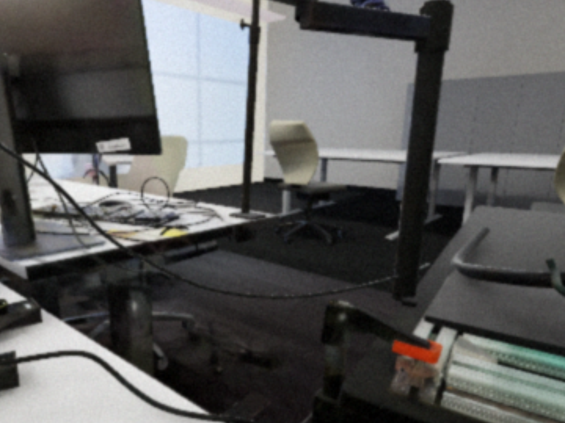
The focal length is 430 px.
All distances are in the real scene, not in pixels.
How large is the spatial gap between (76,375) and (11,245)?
525 millimetres

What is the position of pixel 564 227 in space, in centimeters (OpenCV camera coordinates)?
(68.2, 4.8, 115.4)

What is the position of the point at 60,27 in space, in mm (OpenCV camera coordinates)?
(-419, -342, 772)

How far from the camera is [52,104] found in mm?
809

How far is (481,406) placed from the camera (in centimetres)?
36.8

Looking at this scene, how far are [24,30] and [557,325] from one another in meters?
0.960

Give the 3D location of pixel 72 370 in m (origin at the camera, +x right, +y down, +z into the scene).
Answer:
(-0.212, 0.161, 0.393)

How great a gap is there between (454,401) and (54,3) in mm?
882

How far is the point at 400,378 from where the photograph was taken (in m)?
0.407

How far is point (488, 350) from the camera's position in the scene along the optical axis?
43.2 centimetres

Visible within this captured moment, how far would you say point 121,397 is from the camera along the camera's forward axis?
358 millimetres

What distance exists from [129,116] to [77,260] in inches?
11.57

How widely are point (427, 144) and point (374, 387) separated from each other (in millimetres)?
321

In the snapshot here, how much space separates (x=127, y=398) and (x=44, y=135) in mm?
698

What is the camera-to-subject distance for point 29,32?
785 mm

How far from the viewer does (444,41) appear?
22.04 inches

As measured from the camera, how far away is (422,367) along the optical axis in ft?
1.318

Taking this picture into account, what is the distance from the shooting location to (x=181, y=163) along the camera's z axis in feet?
6.028
